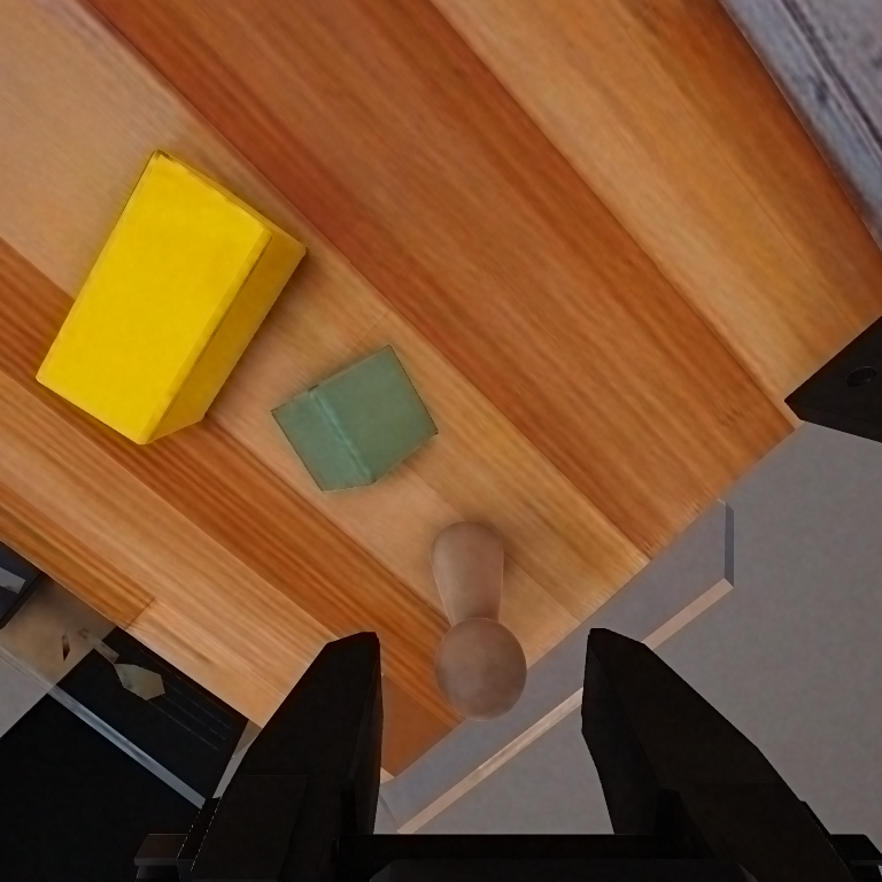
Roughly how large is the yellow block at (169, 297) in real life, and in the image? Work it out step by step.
Physical span ~ 6.0 cm
Endpoints: (95, 417), (234, 194)
Span in pixels = sqrt((234 - 95)**2 + (417 - 194)**2) = 263 px
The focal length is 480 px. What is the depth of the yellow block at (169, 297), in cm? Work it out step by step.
Distance = focal length * physical span / span in pixels = 480 * 6.0 / 263 = 11.0 cm
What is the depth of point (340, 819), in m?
0.066
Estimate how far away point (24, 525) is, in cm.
15.0
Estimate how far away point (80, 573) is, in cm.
15.5
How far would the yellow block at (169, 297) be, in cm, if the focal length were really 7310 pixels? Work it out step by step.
Distance = focal length * physical span / span in pixels = 7310 * 6.0 / 263 = 166.8 cm
